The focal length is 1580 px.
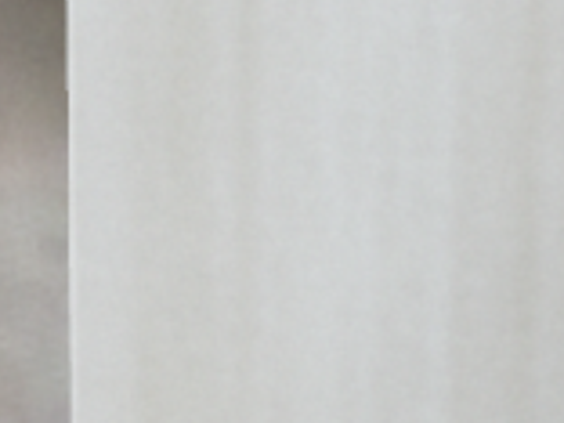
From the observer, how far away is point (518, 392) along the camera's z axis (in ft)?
0.596

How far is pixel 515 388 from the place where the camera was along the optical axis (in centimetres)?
18.2

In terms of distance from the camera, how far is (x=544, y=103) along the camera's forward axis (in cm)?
17.5

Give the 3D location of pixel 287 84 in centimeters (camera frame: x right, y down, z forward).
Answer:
(0.1, -1.4, 17.7)

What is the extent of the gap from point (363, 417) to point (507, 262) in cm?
2.5

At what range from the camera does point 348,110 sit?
0.177m

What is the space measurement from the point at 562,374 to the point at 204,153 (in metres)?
0.048

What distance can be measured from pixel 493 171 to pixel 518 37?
0.60 inches

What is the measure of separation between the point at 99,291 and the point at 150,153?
0.056ft

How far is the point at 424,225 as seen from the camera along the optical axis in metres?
0.179

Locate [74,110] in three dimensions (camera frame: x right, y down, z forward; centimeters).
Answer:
(-2.3, -1.1, 18.0)

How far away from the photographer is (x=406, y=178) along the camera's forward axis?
17.8 cm

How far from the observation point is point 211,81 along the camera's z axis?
0.178m

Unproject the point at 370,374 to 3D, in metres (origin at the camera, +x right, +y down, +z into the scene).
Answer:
(0.010, 0.019, 0.183)

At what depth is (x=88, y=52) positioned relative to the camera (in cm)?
17.9

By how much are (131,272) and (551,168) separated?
1.94 inches

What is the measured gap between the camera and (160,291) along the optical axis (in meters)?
0.183

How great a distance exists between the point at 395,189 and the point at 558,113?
0.020 metres
